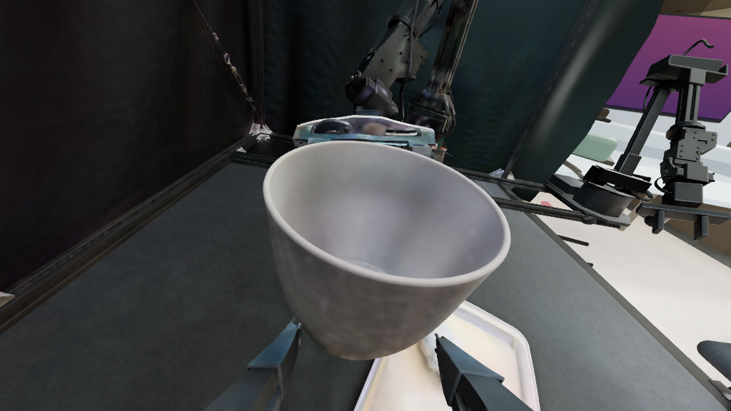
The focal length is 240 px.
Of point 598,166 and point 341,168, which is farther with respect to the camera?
point 598,166

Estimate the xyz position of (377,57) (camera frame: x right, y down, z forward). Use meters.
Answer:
(0.016, -0.198, 0.320)

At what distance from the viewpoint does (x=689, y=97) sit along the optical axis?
0.491 m

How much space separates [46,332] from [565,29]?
1.020 metres

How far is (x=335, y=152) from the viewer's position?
0.554 ft

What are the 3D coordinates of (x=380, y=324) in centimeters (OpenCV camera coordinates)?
(0.6, 4.8, 9.6)

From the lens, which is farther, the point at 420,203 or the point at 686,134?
the point at 686,134

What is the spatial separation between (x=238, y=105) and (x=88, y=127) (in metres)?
0.356

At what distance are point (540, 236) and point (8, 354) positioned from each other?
28.93 inches

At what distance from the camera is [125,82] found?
305mm

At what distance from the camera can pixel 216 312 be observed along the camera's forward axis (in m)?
0.249

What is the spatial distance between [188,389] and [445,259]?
0.228 metres

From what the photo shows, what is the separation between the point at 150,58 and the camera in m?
0.330

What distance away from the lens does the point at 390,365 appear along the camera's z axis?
0.772 feet

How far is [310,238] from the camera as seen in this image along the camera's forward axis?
188mm

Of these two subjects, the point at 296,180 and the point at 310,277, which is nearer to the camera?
the point at 310,277

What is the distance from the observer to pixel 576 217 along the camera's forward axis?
61.9cm
